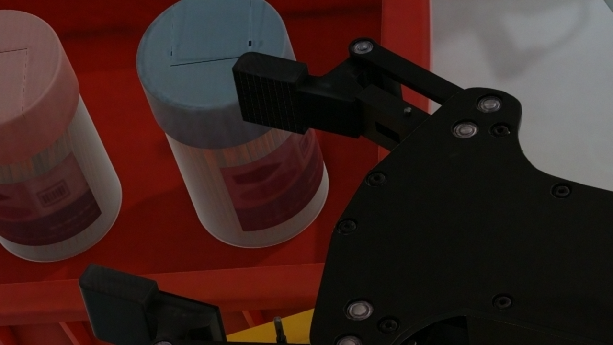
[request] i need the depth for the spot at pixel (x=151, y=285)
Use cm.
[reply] 46.8 centimeters or so.
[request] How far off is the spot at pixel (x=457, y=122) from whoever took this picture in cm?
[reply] It's roughly 48.9 centimeters from the lens.
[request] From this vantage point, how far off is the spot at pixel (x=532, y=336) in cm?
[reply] 44.4 centimeters or so.
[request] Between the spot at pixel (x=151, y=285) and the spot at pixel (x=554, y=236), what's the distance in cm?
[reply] Approximately 9.2 centimeters.
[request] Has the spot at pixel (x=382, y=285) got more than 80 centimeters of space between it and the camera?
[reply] no
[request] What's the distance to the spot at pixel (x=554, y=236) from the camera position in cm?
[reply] I'd say 45.8 centimeters.
